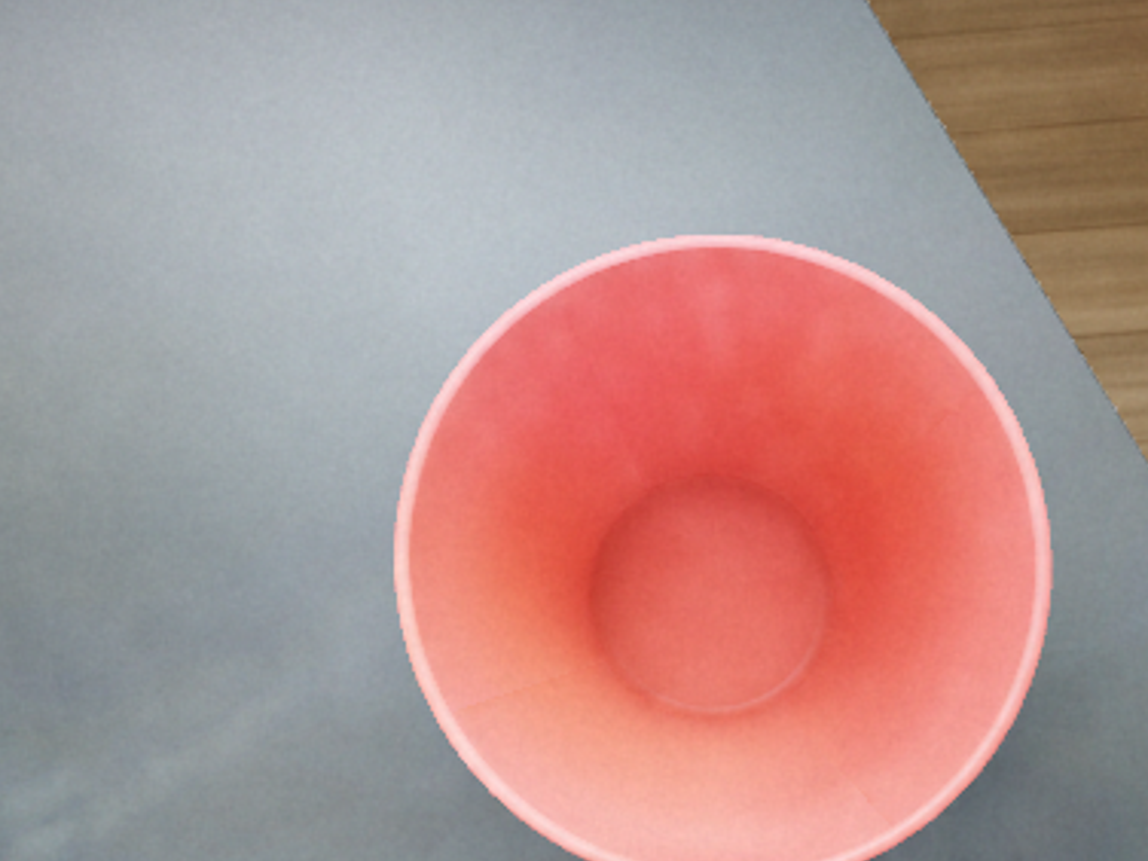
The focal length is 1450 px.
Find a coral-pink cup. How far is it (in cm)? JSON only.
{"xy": [691, 651], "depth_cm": 27.0}
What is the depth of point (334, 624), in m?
0.278
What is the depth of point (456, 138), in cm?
29.6
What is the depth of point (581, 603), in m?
0.266
